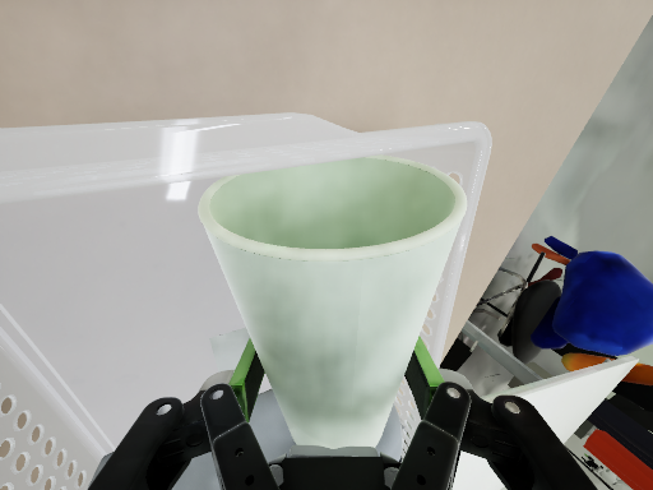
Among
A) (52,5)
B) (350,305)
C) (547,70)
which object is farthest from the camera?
(547,70)

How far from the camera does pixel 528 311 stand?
148.0 cm

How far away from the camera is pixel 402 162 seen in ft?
0.38

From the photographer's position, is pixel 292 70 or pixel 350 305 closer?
pixel 350 305

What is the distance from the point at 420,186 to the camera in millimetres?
109

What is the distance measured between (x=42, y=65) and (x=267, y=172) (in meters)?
0.08

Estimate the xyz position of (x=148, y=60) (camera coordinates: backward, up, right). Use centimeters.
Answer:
(-10.2, 7.1, -6.9)

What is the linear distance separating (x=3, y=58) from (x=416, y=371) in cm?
19.4

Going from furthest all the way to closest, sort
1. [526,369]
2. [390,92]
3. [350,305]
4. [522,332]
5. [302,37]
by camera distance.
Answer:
1. [522,332]
2. [526,369]
3. [390,92]
4. [302,37]
5. [350,305]

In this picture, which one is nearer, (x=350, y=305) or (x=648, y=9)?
(x=350, y=305)

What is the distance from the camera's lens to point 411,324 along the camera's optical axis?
0.08 metres

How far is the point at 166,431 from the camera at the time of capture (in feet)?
0.30

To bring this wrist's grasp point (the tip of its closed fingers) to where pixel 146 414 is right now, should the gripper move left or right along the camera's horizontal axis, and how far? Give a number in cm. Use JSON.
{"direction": "left", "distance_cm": 7.0}

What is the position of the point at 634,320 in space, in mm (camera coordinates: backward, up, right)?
(-1148, -332, 1347)

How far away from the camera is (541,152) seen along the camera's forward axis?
22.6 centimetres

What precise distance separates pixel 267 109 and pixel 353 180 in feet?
0.18

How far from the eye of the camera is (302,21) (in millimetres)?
117

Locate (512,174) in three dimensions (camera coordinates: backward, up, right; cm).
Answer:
(-22.2, 6.0, 15.7)

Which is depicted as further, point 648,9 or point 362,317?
point 648,9

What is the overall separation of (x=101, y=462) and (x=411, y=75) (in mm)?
301

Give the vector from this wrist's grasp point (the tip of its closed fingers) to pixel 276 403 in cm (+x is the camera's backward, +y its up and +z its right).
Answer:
(-4.0, -6.6, -4.2)

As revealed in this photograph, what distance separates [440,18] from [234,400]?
209mm

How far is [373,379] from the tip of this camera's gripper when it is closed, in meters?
0.07

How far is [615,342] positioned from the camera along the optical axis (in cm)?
119.0

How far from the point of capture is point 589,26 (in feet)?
0.61

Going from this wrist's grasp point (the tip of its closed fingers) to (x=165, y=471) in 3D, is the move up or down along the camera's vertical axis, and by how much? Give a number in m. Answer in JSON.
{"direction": "down", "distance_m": 0.031}
